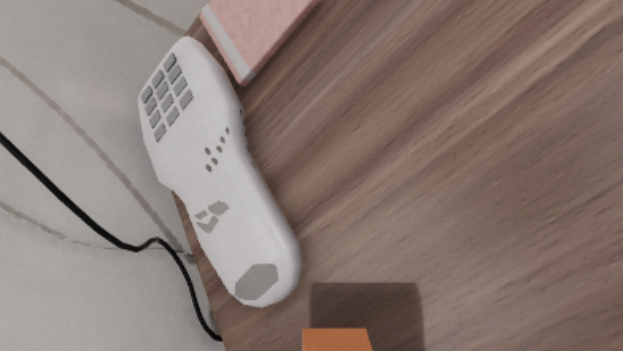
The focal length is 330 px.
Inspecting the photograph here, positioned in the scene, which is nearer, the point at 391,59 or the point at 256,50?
the point at 391,59

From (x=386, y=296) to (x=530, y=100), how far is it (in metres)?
0.101

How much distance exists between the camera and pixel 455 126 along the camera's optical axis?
148 millimetres

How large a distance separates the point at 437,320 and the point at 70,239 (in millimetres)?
191

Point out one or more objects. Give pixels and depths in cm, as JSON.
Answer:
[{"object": "remote control", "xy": [212, 119], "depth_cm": 20.1}, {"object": "notebook", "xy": [282, 5], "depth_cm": 19.8}]

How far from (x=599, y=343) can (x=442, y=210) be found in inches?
2.42

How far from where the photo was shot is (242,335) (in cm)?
19.7

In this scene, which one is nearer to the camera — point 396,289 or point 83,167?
point 396,289

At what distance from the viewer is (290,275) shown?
0.566 feet

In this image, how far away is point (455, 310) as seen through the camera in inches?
5.59

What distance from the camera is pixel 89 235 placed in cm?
19.1

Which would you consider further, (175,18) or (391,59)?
(175,18)

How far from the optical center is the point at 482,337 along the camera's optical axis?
0.136 metres

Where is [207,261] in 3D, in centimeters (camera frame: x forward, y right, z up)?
(22.0, -7.2, -5.7)

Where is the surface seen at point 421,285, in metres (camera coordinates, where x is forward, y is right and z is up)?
(0.149, 0.046, -0.046)

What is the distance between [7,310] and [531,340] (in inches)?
8.56

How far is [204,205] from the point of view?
0.658 feet

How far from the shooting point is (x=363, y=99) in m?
0.172
